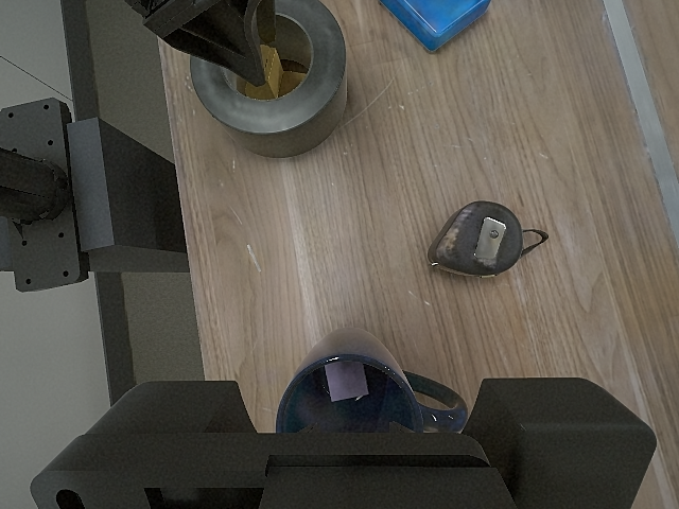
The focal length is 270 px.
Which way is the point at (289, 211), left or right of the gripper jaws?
Left
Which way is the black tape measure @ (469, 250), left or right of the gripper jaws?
Right
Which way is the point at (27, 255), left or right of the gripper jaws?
Left
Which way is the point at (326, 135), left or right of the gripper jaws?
Left
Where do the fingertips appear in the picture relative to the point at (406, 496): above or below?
Above
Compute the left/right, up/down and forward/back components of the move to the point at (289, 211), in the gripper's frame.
Left: 62mm, up: 93mm and forward: 157mm
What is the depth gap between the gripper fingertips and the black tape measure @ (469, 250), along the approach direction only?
104mm
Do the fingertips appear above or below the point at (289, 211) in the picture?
Below
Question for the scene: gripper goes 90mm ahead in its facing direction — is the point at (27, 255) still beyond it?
Yes
